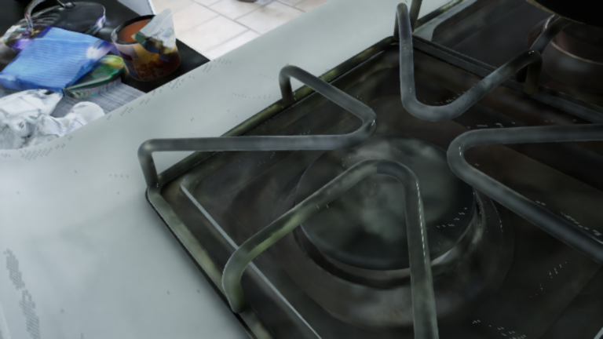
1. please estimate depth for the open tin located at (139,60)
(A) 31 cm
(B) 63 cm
(B) 63 cm
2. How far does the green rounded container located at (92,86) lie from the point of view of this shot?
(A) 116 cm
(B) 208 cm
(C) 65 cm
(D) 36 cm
(C) 65 cm
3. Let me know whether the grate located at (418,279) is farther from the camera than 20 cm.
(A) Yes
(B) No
(B) No
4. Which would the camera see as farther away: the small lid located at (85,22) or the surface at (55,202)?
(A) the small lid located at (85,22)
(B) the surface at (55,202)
(A) the small lid located at (85,22)
